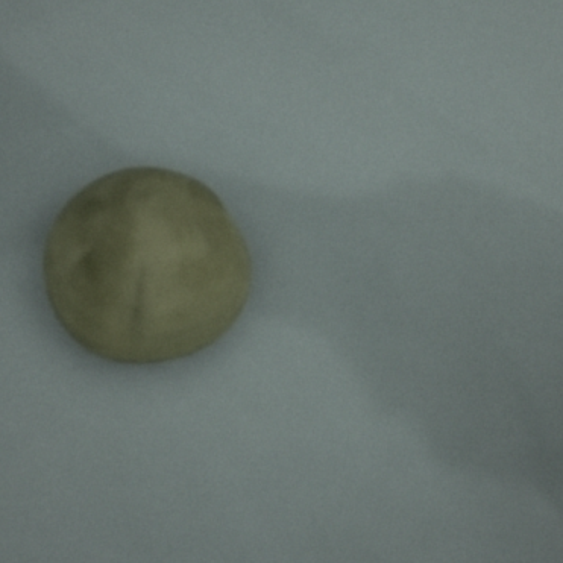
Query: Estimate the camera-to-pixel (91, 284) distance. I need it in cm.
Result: Pixel (91, 284) appears at a camera distance of 13.9 cm.
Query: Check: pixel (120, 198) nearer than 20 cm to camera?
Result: Yes.
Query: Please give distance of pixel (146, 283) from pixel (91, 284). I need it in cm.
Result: Between pixel (146, 283) and pixel (91, 284), the distance is 1.5 cm.
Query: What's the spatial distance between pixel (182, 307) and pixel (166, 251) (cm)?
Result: The segment joining pixel (182, 307) and pixel (166, 251) has a length of 1.7 cm.
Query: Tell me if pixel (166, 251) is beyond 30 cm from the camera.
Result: No.
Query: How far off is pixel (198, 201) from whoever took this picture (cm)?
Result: Seen from the camera, pixel (198, 201) lies at a depth of 14.5 cm.
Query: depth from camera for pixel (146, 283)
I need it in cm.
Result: Relative to the camera, pixel (146, 283) sits at a depth of 13.8 cm.
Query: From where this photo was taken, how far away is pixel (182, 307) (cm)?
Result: The distance between the lens and pixel (182, 307) is 14.4 cm.
